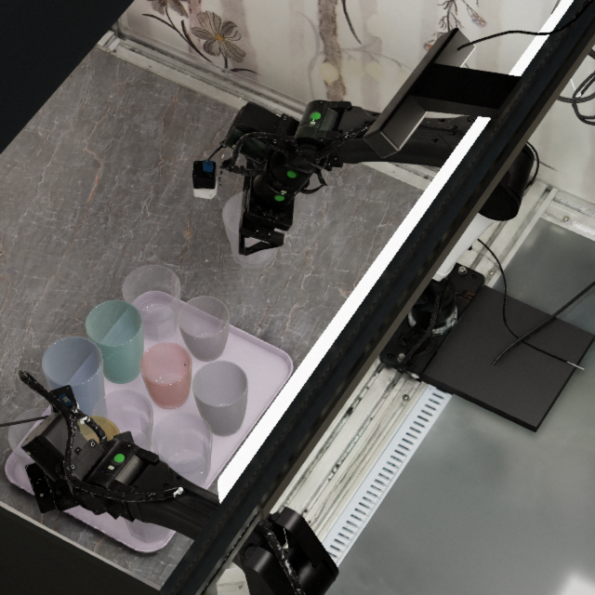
distance the frosted clear glass at <223, 381> and the pink glass at <167, 389>
In feet, please.
=> 0.3 ft or so.
Give me the direct distance from the surface at <240, 102> to the surface at <453, 260>. In feet, please.
=> roughly 2.0 ft
In this picture, how far from the camera is the pink glass at <167, 389> in feet?
=> Approximately 9.9 ft.
From this vantage point, how far off is the frosted clear glass at <223, 381> in feet?
=> 9.9 ft from the camera.
From the surface at <158, 485>, how far is the surface at <126, 561> in feet?
=> Around 1.4 ft.
